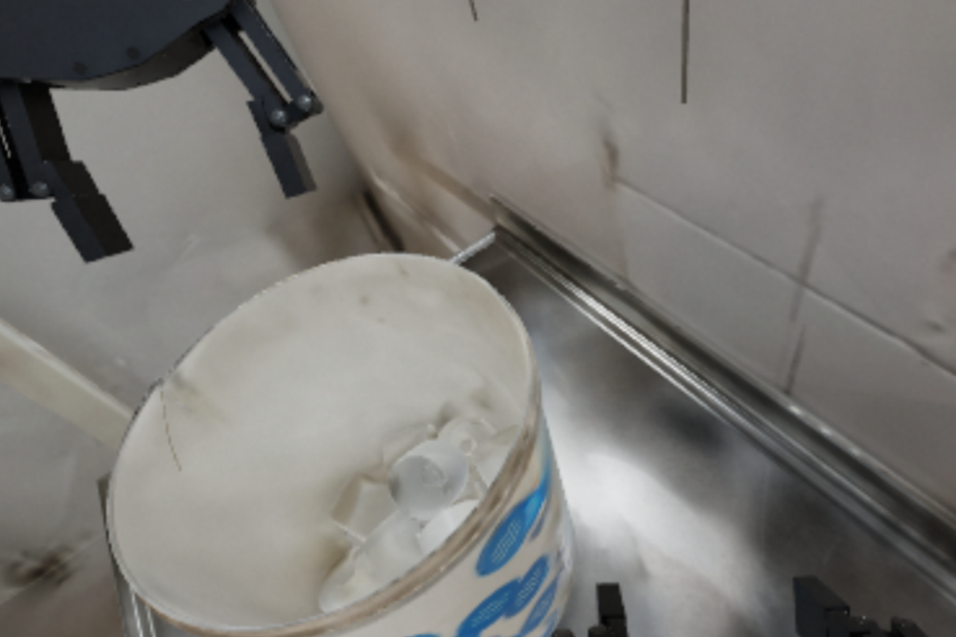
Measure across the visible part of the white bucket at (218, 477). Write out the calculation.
Physical size ≈ 25.6 cm
Opposite edges: (137, 406), (566, 505)
Size in the image = √((566 − 137)² + (505 − 406)²) = 440 px
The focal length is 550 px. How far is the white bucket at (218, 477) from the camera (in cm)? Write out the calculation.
Distance from the camera = focal length × physical size / size in the image = 550 × 25.6 / 440 = 32.0 cm
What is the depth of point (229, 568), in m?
0.330
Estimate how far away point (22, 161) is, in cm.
17.7
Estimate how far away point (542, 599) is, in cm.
38.1
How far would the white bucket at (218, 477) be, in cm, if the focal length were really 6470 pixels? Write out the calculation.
Distance from the camera = focal length × physical size / size in the image = 6470 × 25.6 / 440 = 376.4 cm
